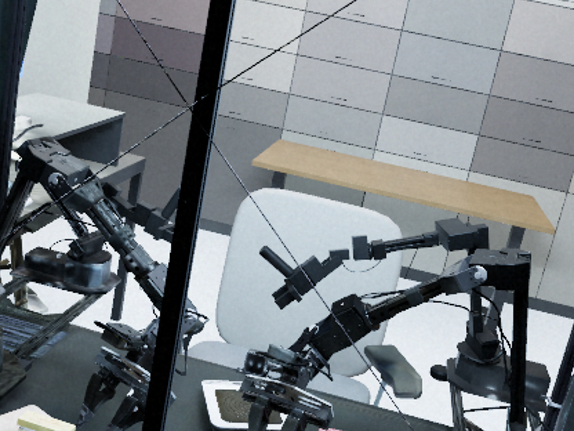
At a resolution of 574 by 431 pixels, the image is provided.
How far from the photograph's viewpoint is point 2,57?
5.027ft

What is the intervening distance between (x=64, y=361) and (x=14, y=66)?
59.0 cm

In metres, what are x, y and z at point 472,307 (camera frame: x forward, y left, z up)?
(1.660, -0.406, -0.200)

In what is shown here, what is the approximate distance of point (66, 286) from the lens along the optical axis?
69.24 inches

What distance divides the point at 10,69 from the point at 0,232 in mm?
431

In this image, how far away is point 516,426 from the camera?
3.785ft

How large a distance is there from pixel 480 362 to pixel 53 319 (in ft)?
3.060

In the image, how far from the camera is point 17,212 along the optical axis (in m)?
1.241

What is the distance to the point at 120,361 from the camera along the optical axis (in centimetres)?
118.7

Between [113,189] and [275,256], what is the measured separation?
0.437 metres

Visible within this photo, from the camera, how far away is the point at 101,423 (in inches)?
51.66

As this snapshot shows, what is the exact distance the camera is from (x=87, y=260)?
176.6 centimetres

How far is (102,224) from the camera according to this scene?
121.6cm

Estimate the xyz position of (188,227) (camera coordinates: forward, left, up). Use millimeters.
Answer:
(724, 94, -11)
